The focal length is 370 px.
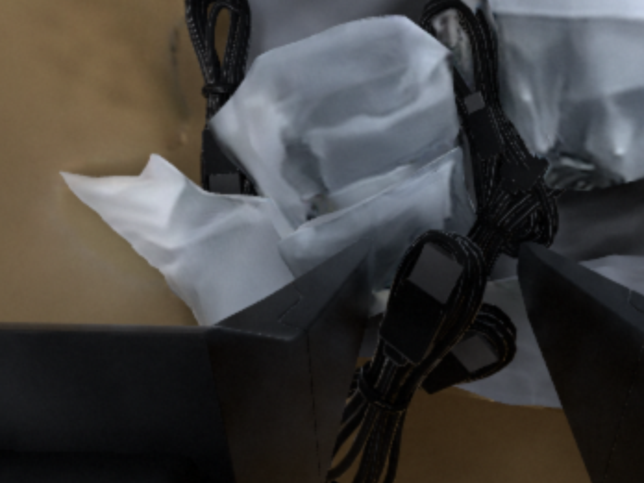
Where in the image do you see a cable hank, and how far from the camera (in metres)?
[430, 306], 0.095 metres

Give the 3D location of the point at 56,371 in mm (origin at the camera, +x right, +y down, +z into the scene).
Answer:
(-22, 11, 44)

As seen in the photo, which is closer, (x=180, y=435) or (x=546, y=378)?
(x=180, y=435)

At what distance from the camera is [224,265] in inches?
6.14

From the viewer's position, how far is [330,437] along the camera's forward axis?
7.9 cm

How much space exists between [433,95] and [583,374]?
84 millimetres

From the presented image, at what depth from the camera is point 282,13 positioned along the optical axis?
0.167 metres

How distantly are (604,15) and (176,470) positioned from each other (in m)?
0.126

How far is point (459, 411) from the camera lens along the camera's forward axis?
195 millimetres

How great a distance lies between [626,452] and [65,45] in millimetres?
190

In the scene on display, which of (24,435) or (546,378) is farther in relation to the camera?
(546,378)

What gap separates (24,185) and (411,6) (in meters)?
0.140

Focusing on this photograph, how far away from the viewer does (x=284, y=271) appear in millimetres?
146

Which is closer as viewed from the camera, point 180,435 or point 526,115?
point 180,435

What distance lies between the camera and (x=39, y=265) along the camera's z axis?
0.146 meters

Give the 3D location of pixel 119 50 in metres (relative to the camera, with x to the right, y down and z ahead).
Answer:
(-0.070, -0.073, 0.156)

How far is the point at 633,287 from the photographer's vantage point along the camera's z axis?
9.8 cm

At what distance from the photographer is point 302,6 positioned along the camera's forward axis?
157 mm
